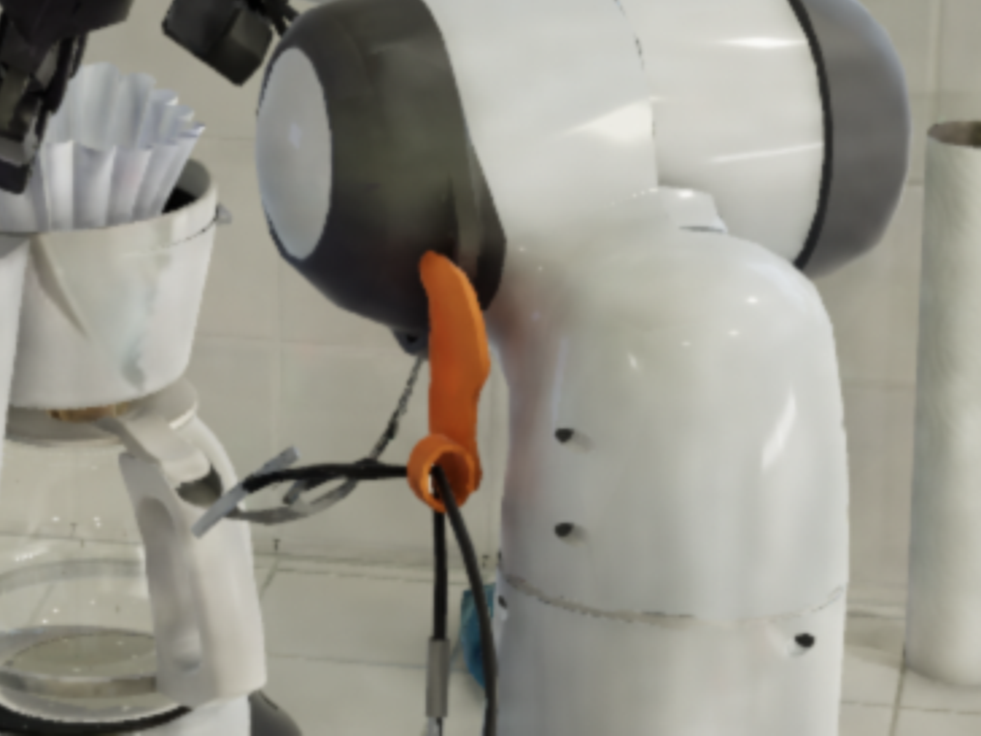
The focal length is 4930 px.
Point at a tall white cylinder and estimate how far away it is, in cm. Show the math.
Position in the image: (947, 394)
Edge pixels: (952, 681), (976, 121)
Span in the image = sqrt((976 - 952)**2 + (681 - 121)**2) = 561 px
Real span ~ 28.2 cm
Distance = focal length * real span / span in the image = 4930 * 28.2 / 561 = 247.8 cm
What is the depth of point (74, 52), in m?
2.140
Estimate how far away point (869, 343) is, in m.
2.536
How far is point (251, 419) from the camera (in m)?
2.631
